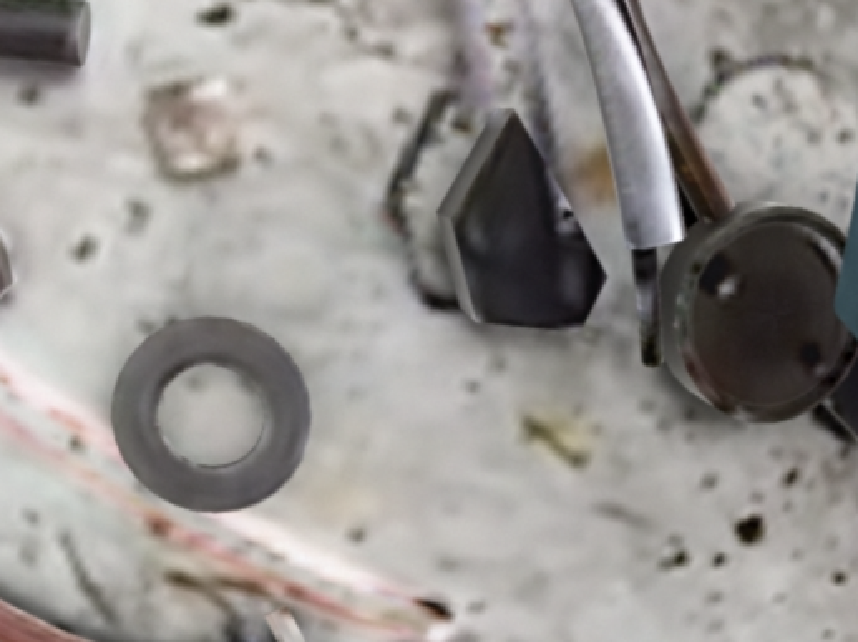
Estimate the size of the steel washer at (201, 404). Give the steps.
True span ≈ 3.0 cm
Endpoints: (141, 344), (282, 485)
Apparent span = √((282 - 141)² + (485 - 344)²) = 199 px
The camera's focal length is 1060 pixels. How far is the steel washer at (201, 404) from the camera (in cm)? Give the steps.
Depth = focal length × true span / apparent span = 1060 × 3.0 / 199 = 16.0 cm
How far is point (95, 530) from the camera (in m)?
0.153
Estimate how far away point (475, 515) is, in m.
0.157
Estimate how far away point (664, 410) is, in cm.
15.8
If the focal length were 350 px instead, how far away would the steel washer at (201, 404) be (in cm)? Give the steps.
Depth = focal length × true span / apparent span = 350 × 3.0 / 199 = 5.3 cm
